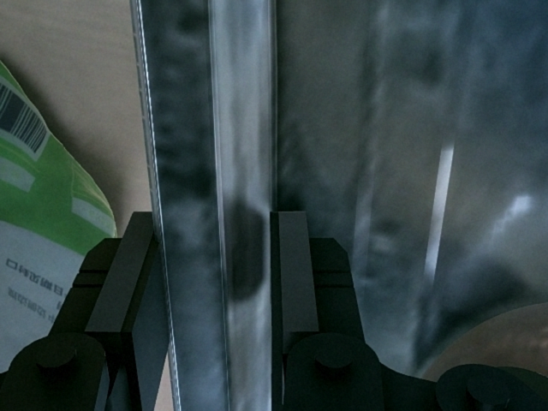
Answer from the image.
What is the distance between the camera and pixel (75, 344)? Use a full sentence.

Looking through the camera, pixel (75, 344) is about 8.8 centimetres away.

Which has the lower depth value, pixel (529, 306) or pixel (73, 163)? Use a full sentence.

Of pixel (529, 306) and pixel (73, 163), the lower depth value goes to pixel (529, 306).

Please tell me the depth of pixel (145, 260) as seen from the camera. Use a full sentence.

The estimated depth of pixel (145, 260) from the camera is 10.7 centimetres.

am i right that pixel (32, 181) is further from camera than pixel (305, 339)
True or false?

True.

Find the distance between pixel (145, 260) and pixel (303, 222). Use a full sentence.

Between pixel (145, 260) and pixel (303, 222), the distance is 2.9 centimetres.

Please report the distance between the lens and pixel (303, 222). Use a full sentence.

From the viewpoint of this photo, pixel (303, 222) is 11.8 centimetres away.

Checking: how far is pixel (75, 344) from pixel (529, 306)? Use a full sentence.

distance from pixel (75, 344) to pixel (529, 306) is roughly 10.1 centimetres

